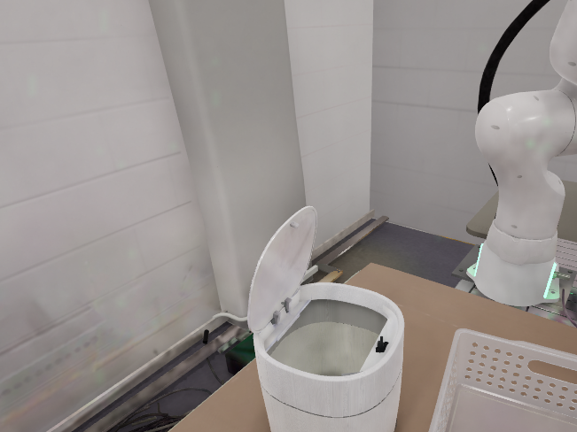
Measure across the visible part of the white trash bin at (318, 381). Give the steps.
Actual size ≈ 13.4 cm
Opposite edges: (256, 357), (404, 326)
Size in pixels = sqrt((404 - 256)^2 + (357 - 326)^2) = 151 px
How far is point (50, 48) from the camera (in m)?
1.145
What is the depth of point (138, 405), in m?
1.534
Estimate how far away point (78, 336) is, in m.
1.438
